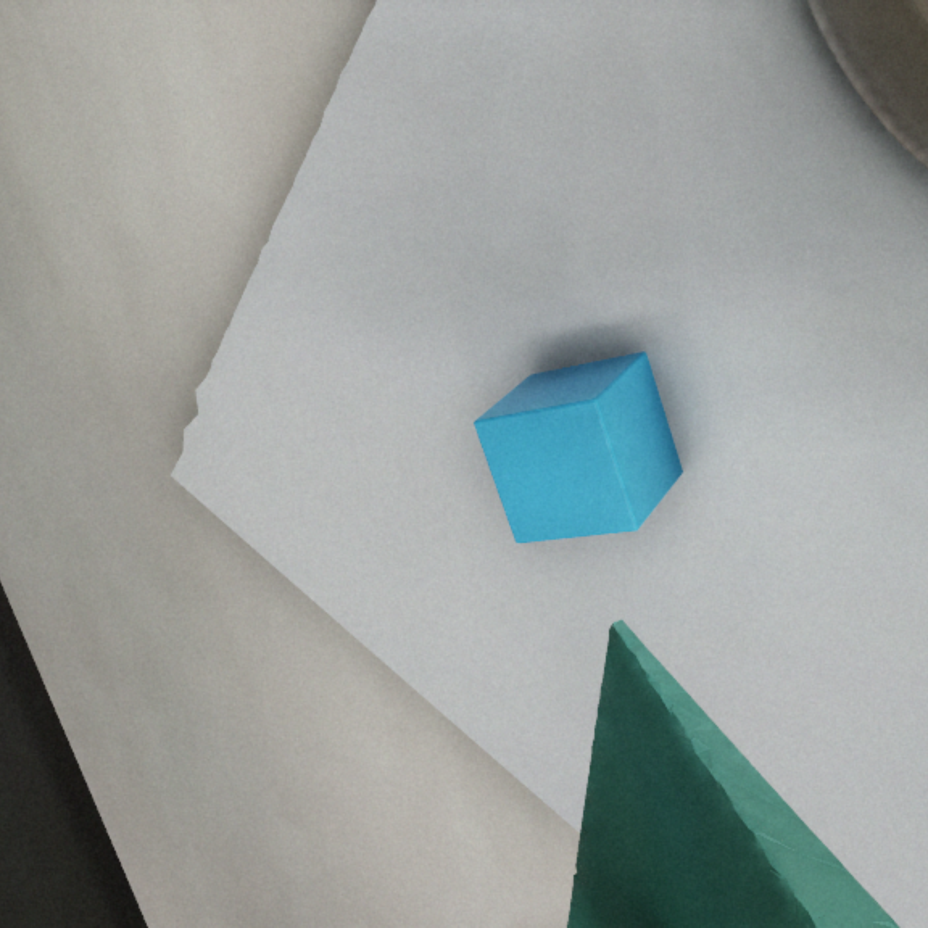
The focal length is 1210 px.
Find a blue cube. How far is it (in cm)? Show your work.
Location: (601, 456)
Edges: (494, 480), (668, 426)
Span in the image = √((668 - 494)² + (480 - 426)²) = 182 px
Real span ≈ 2.7 cm
Depth = focal length · real span / span in the image = 1210 · 2.7 / 182 = 18.0 cm
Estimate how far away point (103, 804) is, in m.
0.323
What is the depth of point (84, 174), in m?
0.234
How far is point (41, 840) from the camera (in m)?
0.312
